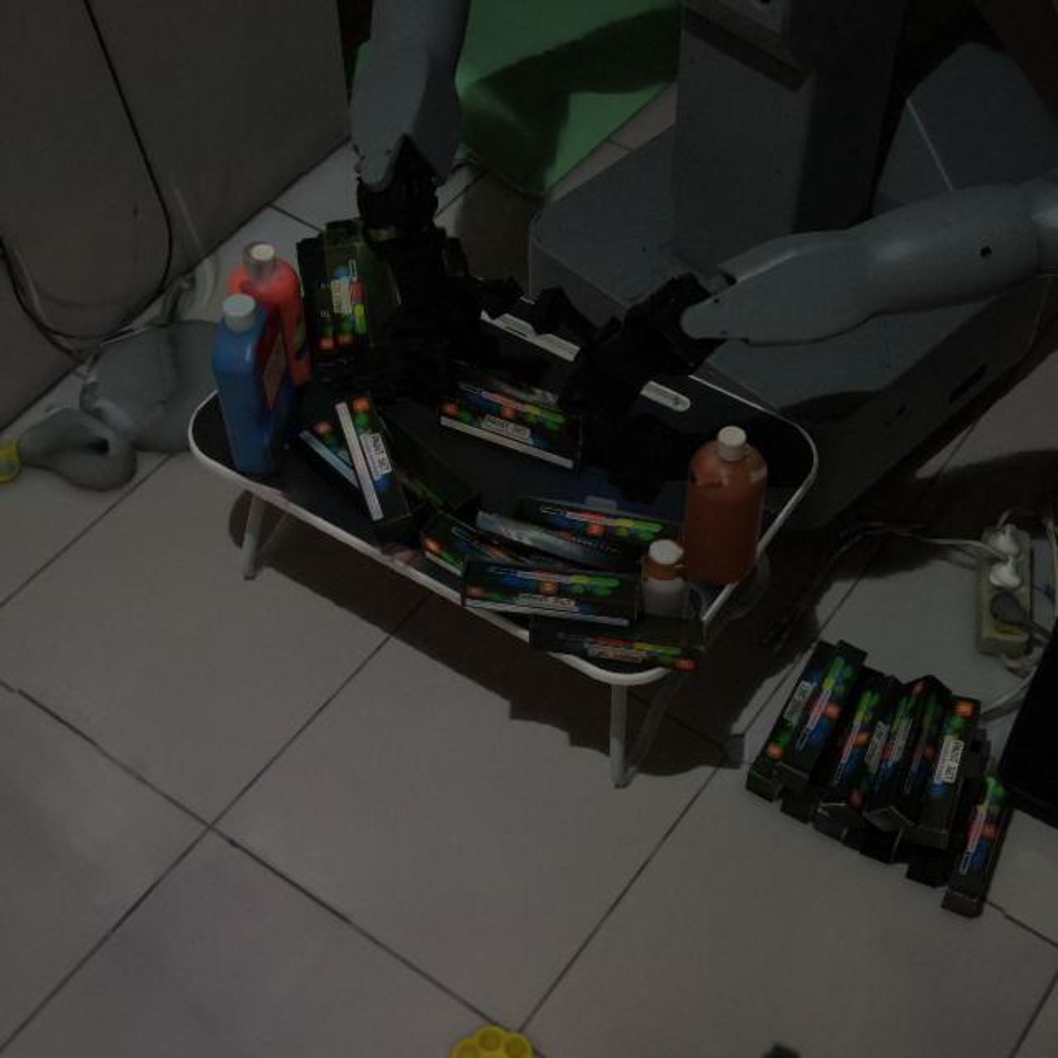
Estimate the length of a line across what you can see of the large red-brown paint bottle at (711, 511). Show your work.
Actual span ~ 7.7 cm
Edge pixels: (684, 509), (762, 517)
Span in pixels = sqrt((762 - 684)**2 + (517 - 509)**2) = 78 px
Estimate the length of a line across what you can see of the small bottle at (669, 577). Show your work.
Actual span ~ 5.3 cm
Edge pixels: (636, 573), (690, 580)
Span in pixels = sqrt((690 - 636)**2 + (580 - 573)**2) = 54 px
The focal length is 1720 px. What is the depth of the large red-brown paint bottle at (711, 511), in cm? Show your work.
Depth = focal length * actual span / span in pixels = 1720 * 7.7 / 78 = 169.8 cm
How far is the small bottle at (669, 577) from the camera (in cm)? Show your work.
Depth = focal length * actual span / span in pixels = 1720 * 5.3 / 54 = 168.8 cm
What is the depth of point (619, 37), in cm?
279.9
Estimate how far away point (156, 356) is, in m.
2.280
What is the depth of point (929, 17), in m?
1.984
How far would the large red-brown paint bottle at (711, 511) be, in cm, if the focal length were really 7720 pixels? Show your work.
Depth = focal length * actual span / span in pixels = 7720 * 7.7 / 78 = 762.1 cm
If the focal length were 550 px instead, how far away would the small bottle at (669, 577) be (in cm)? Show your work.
Depth = focal length * actual span / span in pixels = 550 * 5.3 / 54 = 54.0 cm
